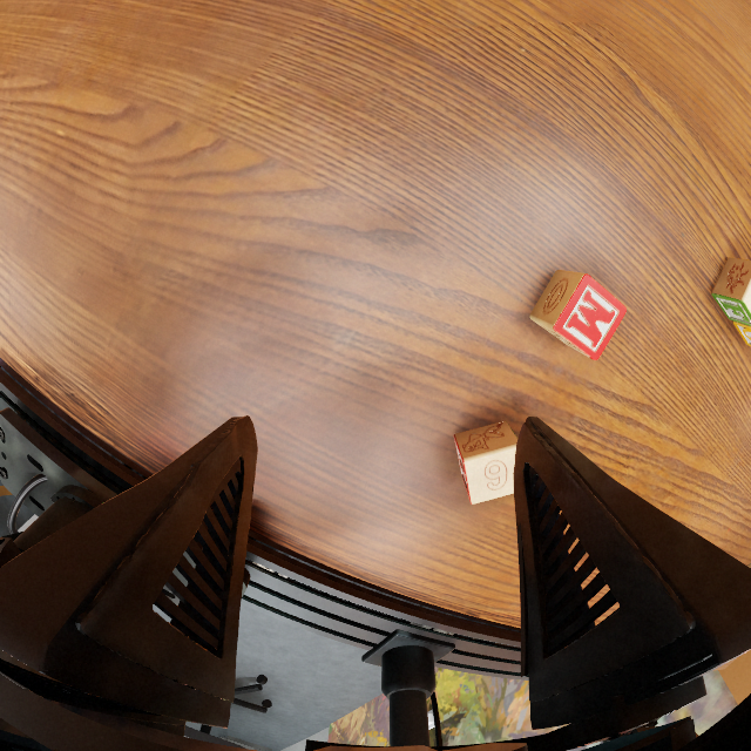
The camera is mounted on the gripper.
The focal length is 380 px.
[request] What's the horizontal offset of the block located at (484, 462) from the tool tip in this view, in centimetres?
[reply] 4.8 centimetres to the right
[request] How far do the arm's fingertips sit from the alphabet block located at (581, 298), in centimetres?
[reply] 11.2 centimetres
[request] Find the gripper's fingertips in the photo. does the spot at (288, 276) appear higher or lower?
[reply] higher
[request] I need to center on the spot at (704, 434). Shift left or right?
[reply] right
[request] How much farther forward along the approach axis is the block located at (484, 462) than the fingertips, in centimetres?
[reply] 4.7 centimetres
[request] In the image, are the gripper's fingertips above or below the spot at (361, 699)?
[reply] above
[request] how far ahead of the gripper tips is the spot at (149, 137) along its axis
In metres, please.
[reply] 0.125 metres
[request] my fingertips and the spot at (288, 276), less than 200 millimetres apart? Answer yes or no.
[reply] yes
